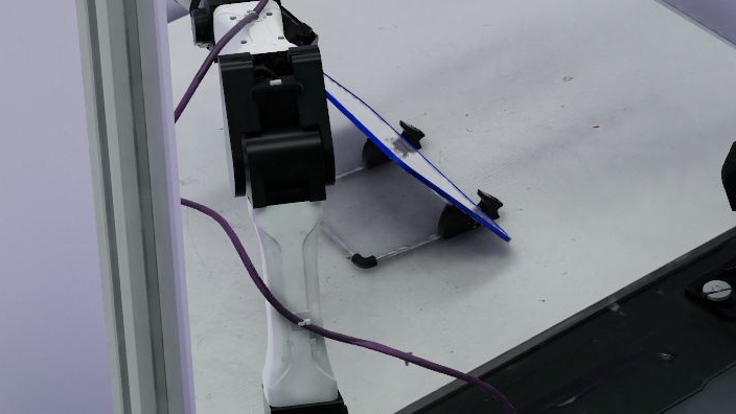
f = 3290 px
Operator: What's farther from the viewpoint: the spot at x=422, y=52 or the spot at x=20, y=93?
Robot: spot at x=422, y=52
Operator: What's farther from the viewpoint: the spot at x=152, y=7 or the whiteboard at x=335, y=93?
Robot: whiteboard at x=335, y=93
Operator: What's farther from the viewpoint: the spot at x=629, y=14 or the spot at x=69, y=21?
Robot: spot at x=629, y=14
